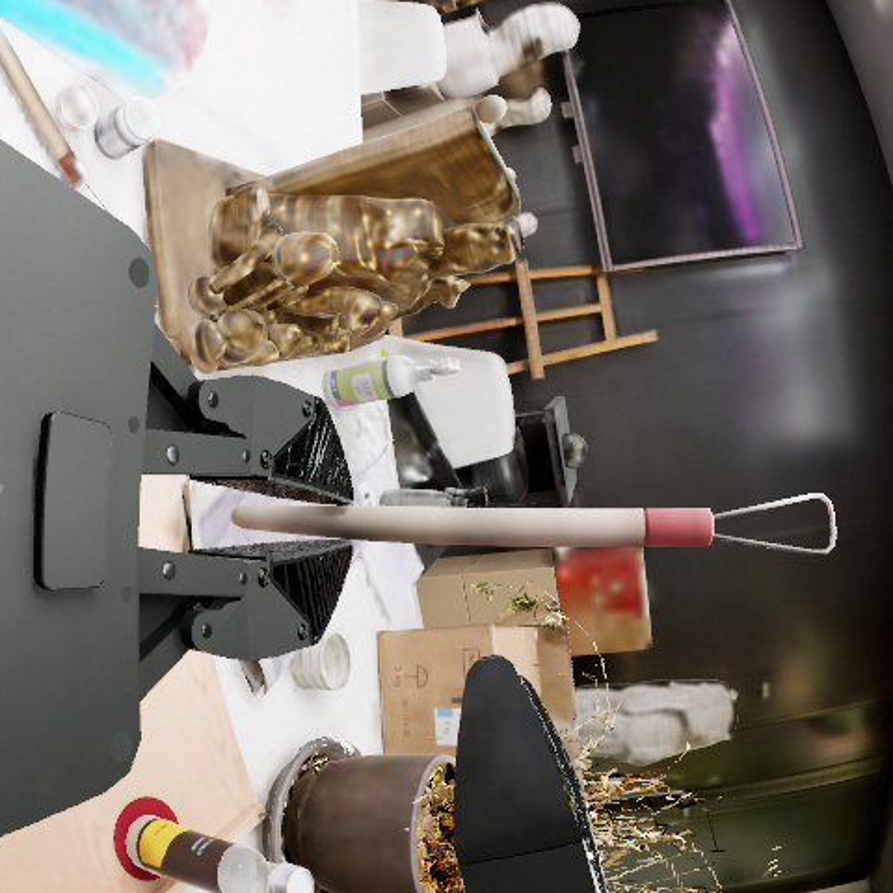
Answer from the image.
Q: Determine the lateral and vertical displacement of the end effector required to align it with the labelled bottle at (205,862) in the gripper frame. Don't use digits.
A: left: two hundred twenty-one millimetres, down: two hundred ninety-five millimetres
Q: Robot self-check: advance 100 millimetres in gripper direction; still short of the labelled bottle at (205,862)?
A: yes
